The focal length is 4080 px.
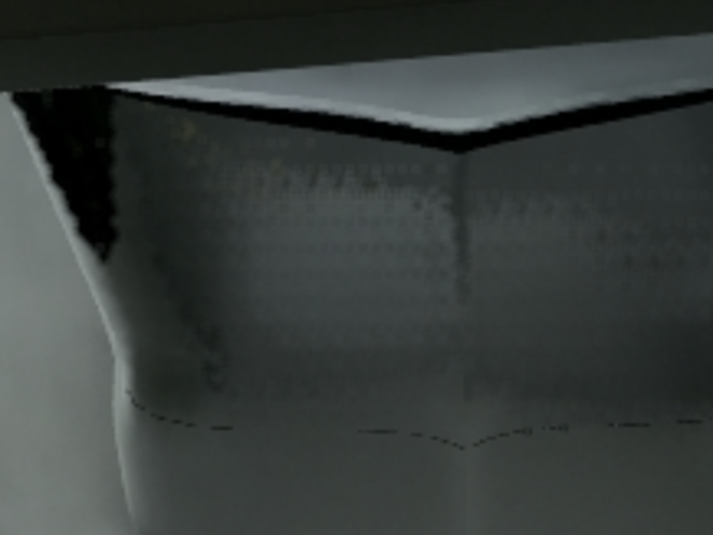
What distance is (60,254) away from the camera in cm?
104.8

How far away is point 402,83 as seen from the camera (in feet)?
2.358

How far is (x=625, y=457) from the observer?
93.1cm

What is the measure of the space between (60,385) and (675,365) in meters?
0.218

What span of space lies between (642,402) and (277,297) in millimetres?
107

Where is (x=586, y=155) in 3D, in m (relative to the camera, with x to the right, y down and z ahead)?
(0.041, -0.020, 0.735)

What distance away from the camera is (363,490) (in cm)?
95.4

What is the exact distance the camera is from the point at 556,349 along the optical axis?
854mm

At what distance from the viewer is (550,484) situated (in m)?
0.950

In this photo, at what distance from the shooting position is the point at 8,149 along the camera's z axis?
1.059m

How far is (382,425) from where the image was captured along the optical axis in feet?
2.966

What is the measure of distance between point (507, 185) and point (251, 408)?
6.57 inches

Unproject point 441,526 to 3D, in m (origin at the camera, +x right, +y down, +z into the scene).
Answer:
(0.020, 0.062, 0.977)

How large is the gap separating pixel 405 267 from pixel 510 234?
3.0cm

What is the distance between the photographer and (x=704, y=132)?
0.736m

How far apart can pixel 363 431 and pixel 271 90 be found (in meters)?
0.204

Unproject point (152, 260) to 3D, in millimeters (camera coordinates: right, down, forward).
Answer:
(-41, -1, 815)
